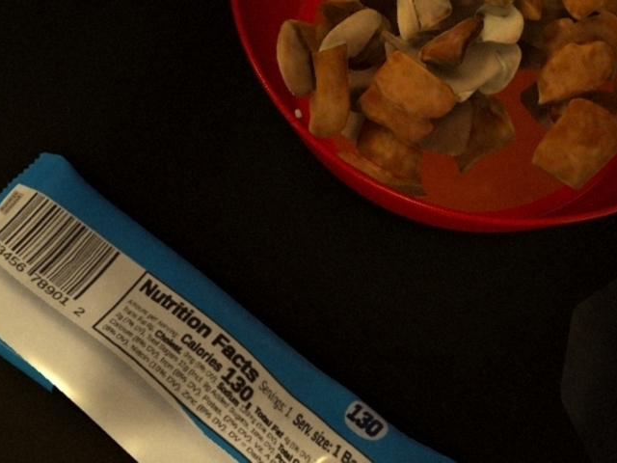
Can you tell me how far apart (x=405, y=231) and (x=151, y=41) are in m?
0.086

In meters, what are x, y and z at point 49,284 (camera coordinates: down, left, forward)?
(0.012, 0.060, 0.197)

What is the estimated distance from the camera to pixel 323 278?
0.214 m

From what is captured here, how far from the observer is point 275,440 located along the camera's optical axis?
7.34 inches

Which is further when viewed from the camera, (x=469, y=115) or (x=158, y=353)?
(x=469, y=115)

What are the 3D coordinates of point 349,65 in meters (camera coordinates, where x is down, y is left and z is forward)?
(-0.042, -0.010, 0.216)

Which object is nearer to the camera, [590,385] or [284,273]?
[590,385]

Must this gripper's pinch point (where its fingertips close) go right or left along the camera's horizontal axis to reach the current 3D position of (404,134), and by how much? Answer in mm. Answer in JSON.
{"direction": "right", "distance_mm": 29}

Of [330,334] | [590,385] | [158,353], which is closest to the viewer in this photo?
[590,385]

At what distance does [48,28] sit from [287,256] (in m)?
0.092

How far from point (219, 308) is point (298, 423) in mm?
32

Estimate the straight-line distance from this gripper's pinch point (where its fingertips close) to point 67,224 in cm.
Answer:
12.1

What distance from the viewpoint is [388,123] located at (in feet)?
0.679

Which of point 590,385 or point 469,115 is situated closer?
point 590,385

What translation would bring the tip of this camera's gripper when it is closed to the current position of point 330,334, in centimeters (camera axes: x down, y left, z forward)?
(1.3, -1.1, 11.7)

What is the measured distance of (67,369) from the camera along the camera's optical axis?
187 millimetres

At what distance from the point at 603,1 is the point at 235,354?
121 mm

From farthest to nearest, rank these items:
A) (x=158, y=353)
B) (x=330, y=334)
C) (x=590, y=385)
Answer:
(x=330, y=334)
(x=158, y=353)
(x=590, y=385)

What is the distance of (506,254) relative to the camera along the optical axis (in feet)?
0.712

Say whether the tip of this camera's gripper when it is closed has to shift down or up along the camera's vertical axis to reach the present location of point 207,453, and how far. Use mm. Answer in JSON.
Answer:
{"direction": "down", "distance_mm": 35}

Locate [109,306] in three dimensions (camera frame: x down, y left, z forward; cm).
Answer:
(1.7, 4.6, 19.5)

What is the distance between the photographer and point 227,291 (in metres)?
0.212

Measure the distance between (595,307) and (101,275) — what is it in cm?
13.7

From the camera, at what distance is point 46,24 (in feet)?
0.767

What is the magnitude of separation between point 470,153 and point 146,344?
0.093m

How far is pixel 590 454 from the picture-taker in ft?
0.283

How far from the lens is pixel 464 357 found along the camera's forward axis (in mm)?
209
